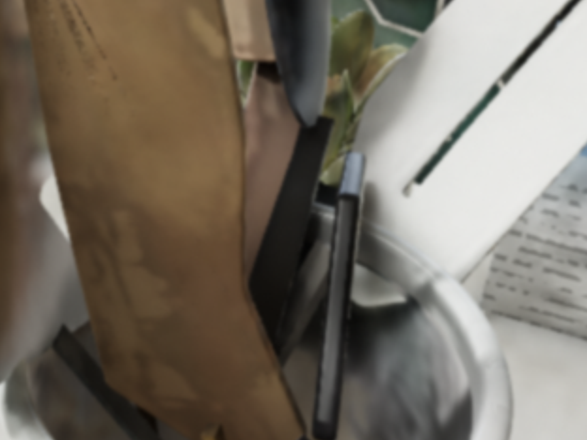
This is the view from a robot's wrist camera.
(1) Roughly how far is the black utensil @ column 294, row 27 from the white turner @ column 418, row 94 in the actual scene?
Solution: ~2.4 inches.
(2) Could you work out the distance between the wooden spatula @ column 138, row 170 and the point at column 518, row 172?
Solution: ~5.1 inches.
(3) depth of the white turner @ column 418, row 94
Solution: ~13.5 inches.
(4) Camera-to-wooden spatula @ column 138, row 170 range?
Solution: ~9.9 inches.
(5) Estimate the camera's range to the black utensil @ column 294, row 27.
Solution: ~11.8 inches.
(6) Which lies at a shorter distance from the camera: the point at column 185, row 108 or the point at column 44, row 356?
Solution: The point at column 185, row 108.
